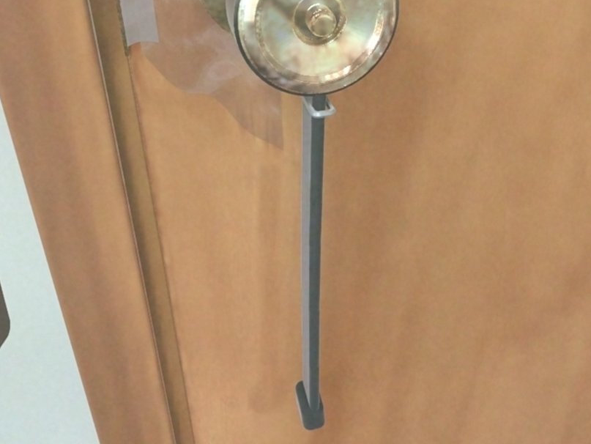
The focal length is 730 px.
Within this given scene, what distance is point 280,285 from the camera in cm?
38.3

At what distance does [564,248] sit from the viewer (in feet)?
1.37

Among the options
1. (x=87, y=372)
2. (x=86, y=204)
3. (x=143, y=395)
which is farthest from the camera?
(x=143, y=395)

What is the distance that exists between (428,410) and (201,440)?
0.15 metres

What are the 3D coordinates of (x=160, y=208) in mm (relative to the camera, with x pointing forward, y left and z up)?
(339, 61, 6)

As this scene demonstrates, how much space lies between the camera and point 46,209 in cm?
30.6

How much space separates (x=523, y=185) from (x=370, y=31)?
0.17 meters

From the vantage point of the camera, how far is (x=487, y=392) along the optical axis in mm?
480

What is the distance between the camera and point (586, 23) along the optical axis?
1.100 feet

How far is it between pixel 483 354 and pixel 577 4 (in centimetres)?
22.5

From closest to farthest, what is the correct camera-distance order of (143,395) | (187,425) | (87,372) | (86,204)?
(86,204) < (87,372) < (143,395) < (187,425)

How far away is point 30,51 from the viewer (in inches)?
10.58

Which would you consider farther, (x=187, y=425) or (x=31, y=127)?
(x=187, y=425)

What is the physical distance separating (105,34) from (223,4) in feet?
0.15

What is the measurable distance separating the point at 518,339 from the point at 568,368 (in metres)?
0.06

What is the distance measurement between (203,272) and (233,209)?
1.53 inches

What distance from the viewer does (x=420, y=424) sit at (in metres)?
0.48

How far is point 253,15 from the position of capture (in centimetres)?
23.2

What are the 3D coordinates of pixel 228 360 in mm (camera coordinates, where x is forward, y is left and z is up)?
(405, 36, -75)

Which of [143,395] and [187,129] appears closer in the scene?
[187,129]

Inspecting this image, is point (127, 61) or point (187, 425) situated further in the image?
point (187, 425)

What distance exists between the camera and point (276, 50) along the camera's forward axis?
24.2 cm

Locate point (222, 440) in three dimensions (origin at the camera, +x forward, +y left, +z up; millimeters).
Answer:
(441, 43, -129)
